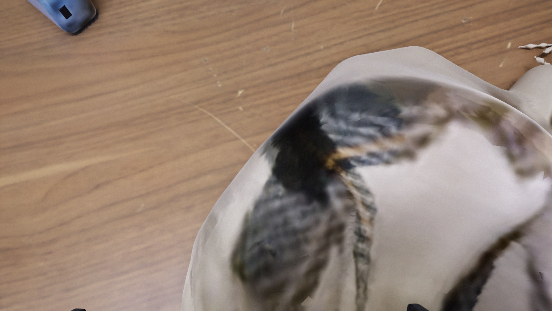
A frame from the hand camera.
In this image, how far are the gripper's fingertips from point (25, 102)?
9.7 in

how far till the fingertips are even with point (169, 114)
6.7 in

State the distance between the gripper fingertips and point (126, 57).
9.1 in

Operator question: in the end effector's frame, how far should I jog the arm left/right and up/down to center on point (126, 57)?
left: 3.8 in; up: 2.0 in

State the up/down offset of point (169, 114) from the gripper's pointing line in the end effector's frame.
up: 0.6 in

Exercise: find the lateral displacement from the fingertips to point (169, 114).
left: 2.4 in

